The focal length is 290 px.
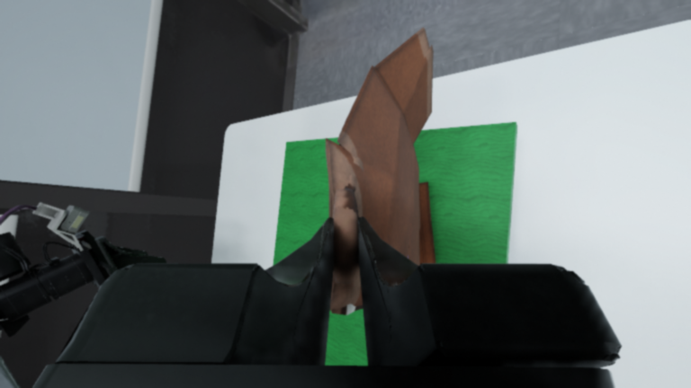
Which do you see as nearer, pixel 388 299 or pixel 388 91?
pixel 388 299

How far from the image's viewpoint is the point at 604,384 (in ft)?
0.091

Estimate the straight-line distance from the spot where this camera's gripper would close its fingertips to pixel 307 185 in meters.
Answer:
0.506

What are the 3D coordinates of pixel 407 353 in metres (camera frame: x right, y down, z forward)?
(0.009, 0.024, 0.044)

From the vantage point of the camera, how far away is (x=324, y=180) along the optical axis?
615mm

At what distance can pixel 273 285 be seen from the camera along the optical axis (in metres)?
0.044

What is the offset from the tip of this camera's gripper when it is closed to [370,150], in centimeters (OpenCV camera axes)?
(1.7, -4.0, 5.3)

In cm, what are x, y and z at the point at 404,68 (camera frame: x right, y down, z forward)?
(5.1, -10.8, 25.0)

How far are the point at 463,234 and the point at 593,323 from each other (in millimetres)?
436

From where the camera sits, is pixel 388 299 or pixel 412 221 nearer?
pixel 388 299

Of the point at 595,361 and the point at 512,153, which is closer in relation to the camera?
the point at 595,361

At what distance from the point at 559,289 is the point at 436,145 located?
0.468m

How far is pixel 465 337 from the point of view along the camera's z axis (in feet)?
0.099

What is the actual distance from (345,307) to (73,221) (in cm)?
54.1

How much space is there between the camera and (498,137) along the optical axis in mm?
421

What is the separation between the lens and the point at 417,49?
257 mm

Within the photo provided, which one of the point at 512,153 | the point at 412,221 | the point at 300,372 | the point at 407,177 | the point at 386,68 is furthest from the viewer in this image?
the point at 512,153

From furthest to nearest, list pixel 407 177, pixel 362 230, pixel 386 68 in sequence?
pixel 407 177 → pixel 386 68 → pixel 362 230

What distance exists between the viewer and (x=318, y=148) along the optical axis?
63.5 cm

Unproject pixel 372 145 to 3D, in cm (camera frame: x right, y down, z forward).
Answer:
(1.9, -3.4, 20.2)

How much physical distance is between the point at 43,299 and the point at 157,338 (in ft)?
2.077

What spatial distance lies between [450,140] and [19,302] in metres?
0.696

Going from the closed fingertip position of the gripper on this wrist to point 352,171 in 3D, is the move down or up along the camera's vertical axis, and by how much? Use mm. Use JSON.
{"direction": "up", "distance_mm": 24}

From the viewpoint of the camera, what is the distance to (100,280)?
497 mm

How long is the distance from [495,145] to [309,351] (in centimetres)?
42.9

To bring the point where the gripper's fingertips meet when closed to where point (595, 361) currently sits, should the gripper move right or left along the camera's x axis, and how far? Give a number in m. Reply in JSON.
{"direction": "right", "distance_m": 0.026}

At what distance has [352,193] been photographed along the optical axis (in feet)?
0.498
